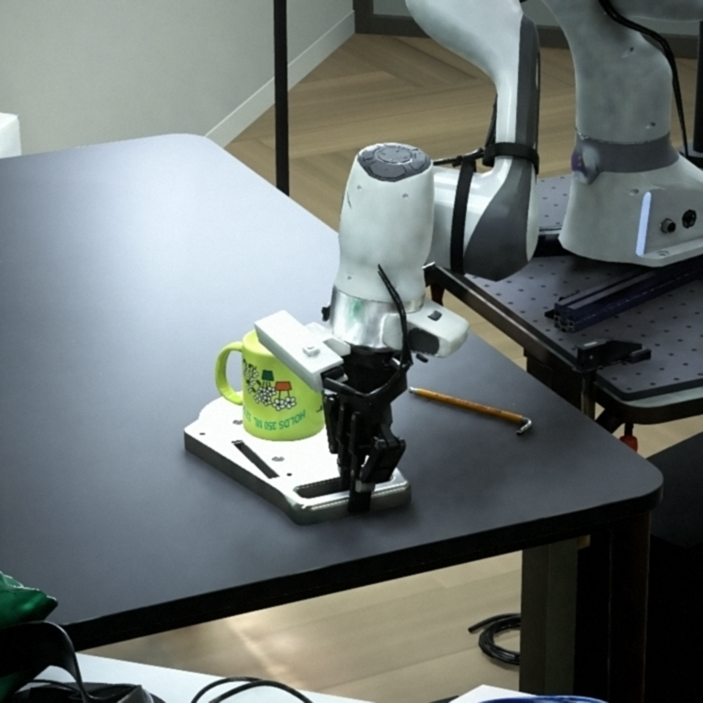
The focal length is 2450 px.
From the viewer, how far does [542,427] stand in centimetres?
257.6

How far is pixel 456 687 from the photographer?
356.2 centimetres

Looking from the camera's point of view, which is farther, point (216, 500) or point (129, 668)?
point (216, 500)

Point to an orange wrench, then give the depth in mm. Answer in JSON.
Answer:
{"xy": [485, 408], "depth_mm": 2604}

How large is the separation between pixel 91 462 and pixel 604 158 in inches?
28.69

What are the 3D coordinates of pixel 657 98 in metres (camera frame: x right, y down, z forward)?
(0.351, -0.290, 2.805)

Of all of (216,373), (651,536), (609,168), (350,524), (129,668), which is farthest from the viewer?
(651,536)

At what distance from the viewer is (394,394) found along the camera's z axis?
91.51 inches

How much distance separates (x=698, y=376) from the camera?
2.663m

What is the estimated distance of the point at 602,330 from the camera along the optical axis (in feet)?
9.127

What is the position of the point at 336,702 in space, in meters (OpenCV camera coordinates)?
(-0.013, 0.303, 2.110)

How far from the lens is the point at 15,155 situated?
400.0cm

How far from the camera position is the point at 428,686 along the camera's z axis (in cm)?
356.5

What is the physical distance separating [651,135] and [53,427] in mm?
774

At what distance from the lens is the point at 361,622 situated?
147.27 inches

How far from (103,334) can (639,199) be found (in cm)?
63.8

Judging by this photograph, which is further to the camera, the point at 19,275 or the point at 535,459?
the point at 19,275

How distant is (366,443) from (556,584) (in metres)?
0.757
